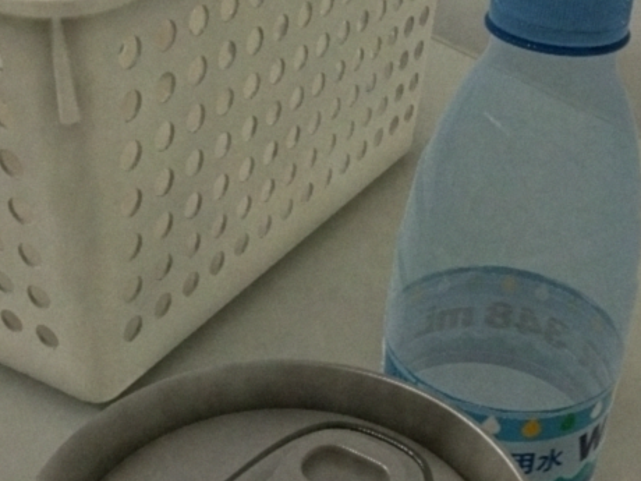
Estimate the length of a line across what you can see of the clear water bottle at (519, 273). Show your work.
Actual span: about 6.0 cm
Opposite edges: (395, 248), (636, 297)
Apparent span = sqrt((636 - 395)^2 + (297 - 248)^2) = 246 px
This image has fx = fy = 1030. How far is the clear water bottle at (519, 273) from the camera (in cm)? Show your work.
Depth = focal length * actual span / apparent span = 1030 * 6.0 / 246 = 25.1 cm
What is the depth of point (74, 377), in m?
0.326
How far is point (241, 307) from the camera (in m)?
0.386
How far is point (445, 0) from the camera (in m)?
0.614
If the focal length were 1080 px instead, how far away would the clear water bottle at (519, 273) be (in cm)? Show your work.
Depth = focal length * actual span / apparent span = 1080 * 6.0 / 246 = 26.3 cm
